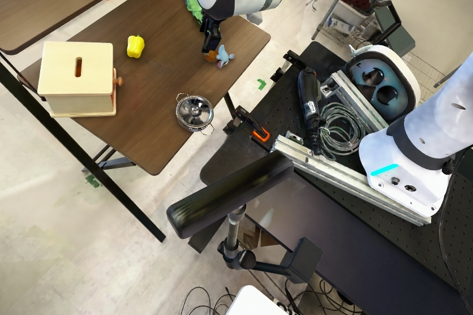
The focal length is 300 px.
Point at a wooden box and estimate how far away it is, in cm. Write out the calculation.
Location: (96, 78)
Endpoints: (80, 41), (80, 117)
Size in the image = 117 - 41 = 76 px
Real size ≈ 18.3 cm
Depth = focal length * real size / size in the image = 300 * 18.3 / 76 = 72.2 cm
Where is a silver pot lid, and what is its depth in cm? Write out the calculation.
Location: (194, 106)
Endpoints: (176, 111), (213, 111)
Size in the image = 213 - 176 = 37 px
Real size ≈ 9.6 cm
Depth = focal length * real size / size in the image = 300 * 9.6 / 37 = 77.8 cm
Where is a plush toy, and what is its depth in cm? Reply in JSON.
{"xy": [218, 54], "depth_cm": 93.1}
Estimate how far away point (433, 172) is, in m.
0.631
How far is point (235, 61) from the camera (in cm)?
96.8
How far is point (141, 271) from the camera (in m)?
1.223
